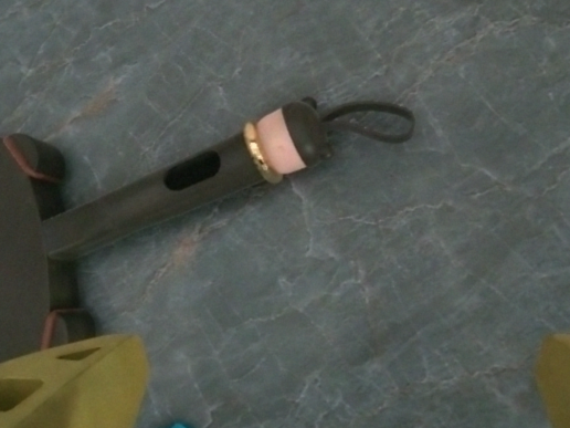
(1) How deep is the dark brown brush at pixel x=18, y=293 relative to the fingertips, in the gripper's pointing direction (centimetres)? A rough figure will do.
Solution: 7 centimetres
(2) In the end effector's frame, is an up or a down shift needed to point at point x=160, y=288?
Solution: Down
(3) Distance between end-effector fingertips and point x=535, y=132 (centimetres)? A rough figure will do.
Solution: 13 centimetres
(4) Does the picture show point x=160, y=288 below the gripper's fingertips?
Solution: No
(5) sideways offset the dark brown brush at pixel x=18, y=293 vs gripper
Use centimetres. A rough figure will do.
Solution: Left by 15 centimetres
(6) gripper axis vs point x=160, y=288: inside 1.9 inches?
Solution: No
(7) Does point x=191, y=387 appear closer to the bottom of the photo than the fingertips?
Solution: Yes
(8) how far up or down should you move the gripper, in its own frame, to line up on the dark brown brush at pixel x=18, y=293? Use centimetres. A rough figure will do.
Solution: Down by 4 centimetres
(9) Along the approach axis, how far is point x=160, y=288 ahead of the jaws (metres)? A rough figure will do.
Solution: 0.07 metres
